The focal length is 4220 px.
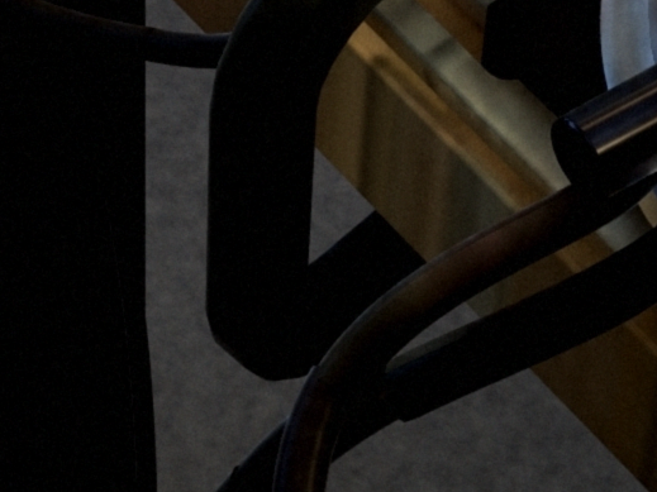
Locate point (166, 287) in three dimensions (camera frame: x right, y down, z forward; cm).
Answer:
(-6.1, 1.6, 159.2)

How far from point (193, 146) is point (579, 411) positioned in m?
0.953

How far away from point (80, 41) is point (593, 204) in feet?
0.386

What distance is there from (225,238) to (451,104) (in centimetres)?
4.5

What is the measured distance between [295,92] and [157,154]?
97.7cm

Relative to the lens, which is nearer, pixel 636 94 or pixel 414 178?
pixel 636 94

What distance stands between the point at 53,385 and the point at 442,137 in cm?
54.4

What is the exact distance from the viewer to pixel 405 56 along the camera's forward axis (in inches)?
26.43

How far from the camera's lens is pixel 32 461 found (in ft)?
4.018

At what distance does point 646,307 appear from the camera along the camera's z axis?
2.054 ft

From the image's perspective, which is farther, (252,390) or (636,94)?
(252,390)

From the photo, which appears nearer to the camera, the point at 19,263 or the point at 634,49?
the point at 634,49

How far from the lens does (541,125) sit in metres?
0.661

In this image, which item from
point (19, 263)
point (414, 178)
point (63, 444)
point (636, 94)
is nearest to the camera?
point (636, 94)

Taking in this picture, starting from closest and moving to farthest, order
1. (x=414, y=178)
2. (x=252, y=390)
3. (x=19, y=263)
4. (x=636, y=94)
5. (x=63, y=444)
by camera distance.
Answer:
(x=636, y=94)
(x=414, y=178)
(x=19, y=263)
(x=63, y=444)
(x=252, y=390)

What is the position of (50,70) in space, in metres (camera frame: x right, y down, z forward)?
(-0.071, -0.045, 1.071)

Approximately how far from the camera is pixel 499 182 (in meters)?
0.663

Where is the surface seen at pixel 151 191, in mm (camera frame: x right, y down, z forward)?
(-68, -21, 1615)

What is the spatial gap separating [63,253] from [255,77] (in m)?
0.503

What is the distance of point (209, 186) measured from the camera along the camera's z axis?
0.677 metres

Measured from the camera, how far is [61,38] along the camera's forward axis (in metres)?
0.710

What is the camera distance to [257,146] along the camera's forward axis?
65.6 cm

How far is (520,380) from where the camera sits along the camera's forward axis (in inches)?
62.06
